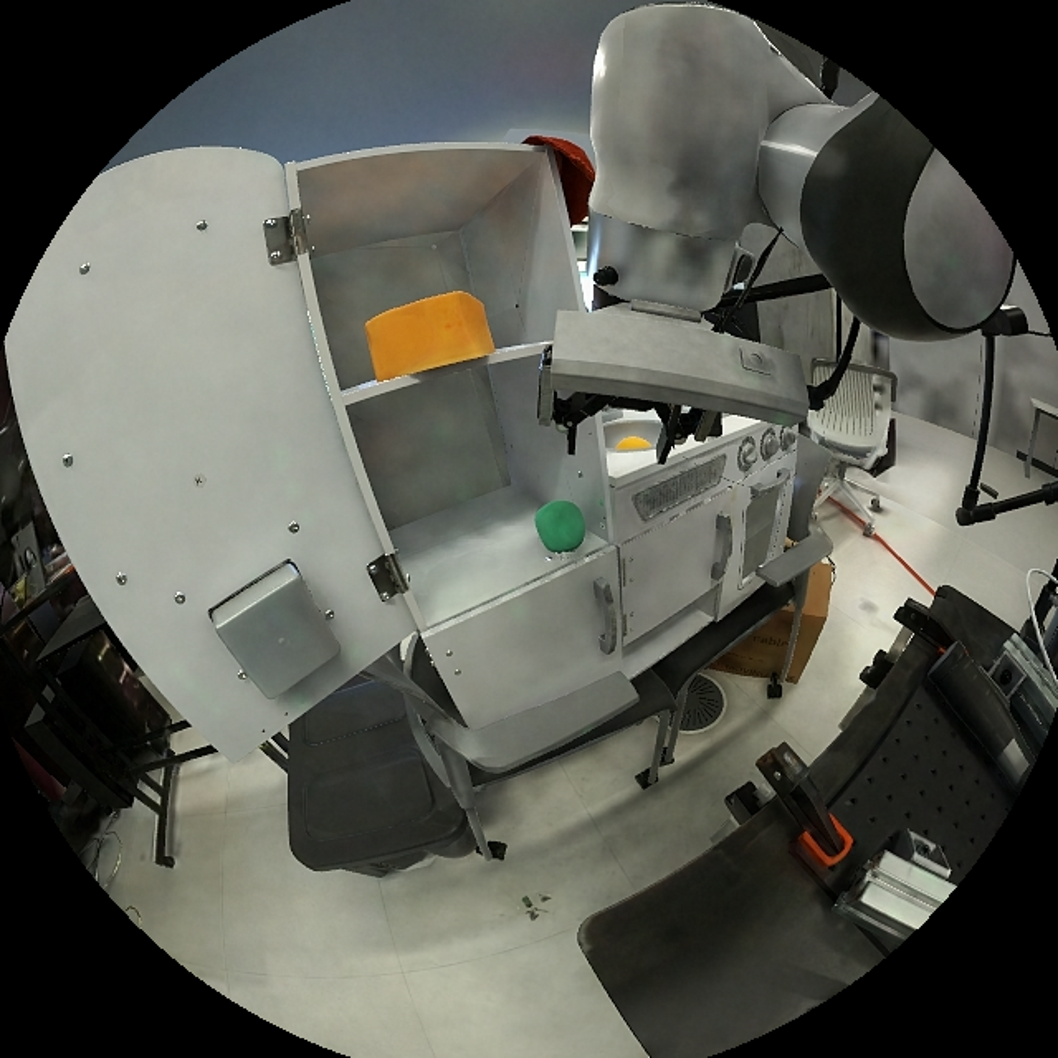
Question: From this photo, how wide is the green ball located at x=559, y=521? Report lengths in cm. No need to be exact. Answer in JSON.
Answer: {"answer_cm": 6}

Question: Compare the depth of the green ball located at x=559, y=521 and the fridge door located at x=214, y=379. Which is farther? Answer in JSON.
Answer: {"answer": "green ball"}

